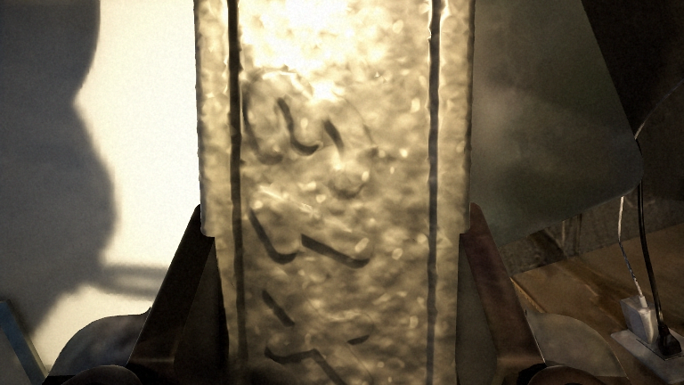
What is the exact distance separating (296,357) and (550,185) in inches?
9.55

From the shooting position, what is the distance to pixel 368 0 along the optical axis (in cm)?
7.5

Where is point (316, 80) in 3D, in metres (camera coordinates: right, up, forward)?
(-0.005, 0.020, 0.076)

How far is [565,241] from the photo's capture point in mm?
1049

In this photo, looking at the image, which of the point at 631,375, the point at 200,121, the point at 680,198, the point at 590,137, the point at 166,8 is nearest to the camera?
the point at 200,121

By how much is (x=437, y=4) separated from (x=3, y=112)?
0.765ft

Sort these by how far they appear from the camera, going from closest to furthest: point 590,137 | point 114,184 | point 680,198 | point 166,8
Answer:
point 166,8 → point 114,184 → point 590,137 → point 680,198

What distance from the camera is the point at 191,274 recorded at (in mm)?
71

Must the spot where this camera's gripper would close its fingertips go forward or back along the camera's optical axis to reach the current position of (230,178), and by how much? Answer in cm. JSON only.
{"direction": "back", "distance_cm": 1.9}

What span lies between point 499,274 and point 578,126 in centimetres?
24.1

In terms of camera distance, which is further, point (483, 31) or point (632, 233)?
point (632, 233)

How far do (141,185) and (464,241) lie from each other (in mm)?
196

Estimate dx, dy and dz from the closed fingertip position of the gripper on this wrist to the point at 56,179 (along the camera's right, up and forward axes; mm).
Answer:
(-149, 15, 126)

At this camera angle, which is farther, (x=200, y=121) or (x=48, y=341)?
(x=48, y=341)

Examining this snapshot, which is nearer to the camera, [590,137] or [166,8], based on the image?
[166,8]

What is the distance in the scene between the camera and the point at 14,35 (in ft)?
0.666

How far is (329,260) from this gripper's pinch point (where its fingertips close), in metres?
0.016

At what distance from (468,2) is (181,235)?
0.201 metres

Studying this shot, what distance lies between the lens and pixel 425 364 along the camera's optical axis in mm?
83

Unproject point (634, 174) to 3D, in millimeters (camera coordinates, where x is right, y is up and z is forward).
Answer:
(187, 12, 270)

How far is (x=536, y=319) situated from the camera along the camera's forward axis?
0.217ft

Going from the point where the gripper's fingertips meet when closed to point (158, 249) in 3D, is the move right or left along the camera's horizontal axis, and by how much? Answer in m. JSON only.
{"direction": "left", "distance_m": 0.100}

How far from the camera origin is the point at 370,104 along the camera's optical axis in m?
0.077

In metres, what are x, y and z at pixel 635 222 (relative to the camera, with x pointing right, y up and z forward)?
(0.716, -0.073, 1.030)

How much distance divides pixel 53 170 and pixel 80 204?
2.1cm

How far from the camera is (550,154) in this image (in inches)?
10.69

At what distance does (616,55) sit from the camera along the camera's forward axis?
3.249 ft
